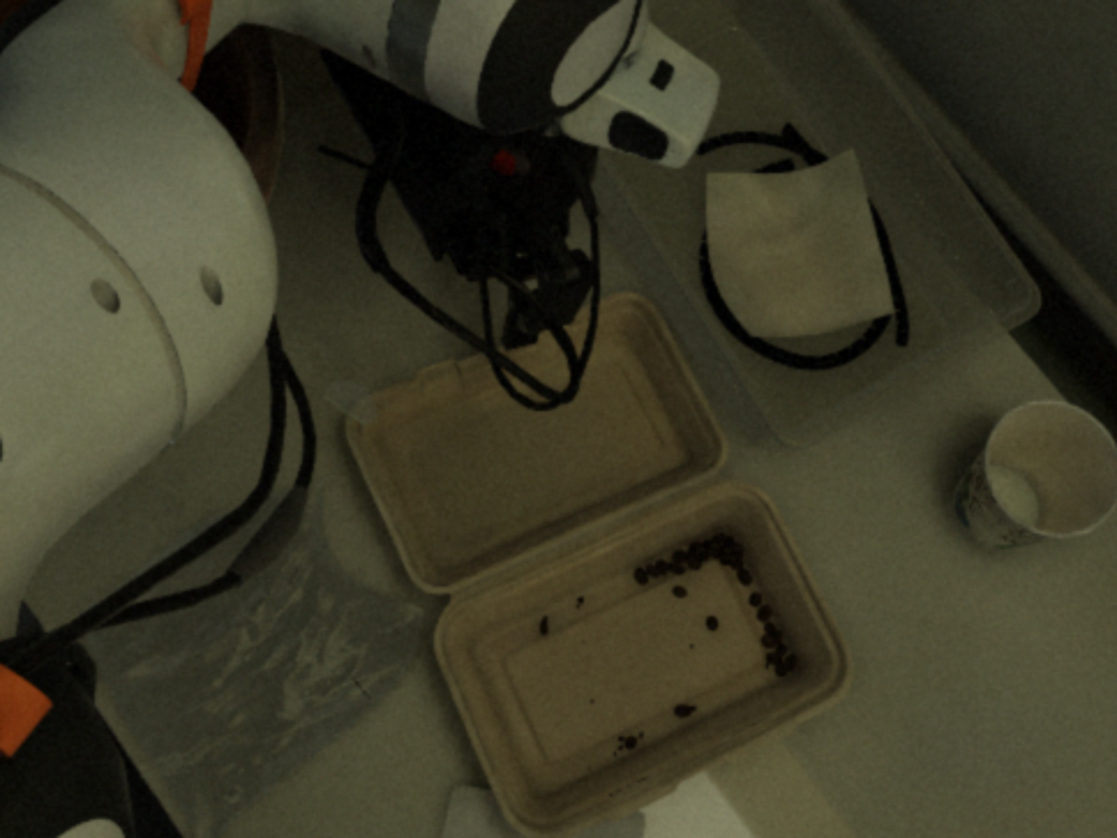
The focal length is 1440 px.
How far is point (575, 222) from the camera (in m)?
1.033
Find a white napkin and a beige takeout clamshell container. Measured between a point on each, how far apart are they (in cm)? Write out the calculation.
White napkin: at (783, 287), depth ≈ 102.1 cm
Beige takeout clamshell container: at (488, 520), depth ≈ 94.6 cm
Offset across the image ≈ 25.8 cm
Depth offset = 102.1 - 94.6 = 7.5 cm
Straight-line distance = √(offset across the image² + depth offset²) = √(25.8² + 7.5²) = 26.9 cm
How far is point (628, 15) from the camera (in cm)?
63.3
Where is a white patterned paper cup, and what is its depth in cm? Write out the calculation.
Pixel: (1065, 469)
Opposite edges: (1021, 404), (1047, 539)
Size in the image = √((1047 - 1021)² + (539 - 404)²) = 137 px
Actual size ≈ 8.6 cm
Distance = focal length · actual size / size in the image = 1440 · 8.6 / 137 = 90.4 cm
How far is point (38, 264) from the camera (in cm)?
38.8
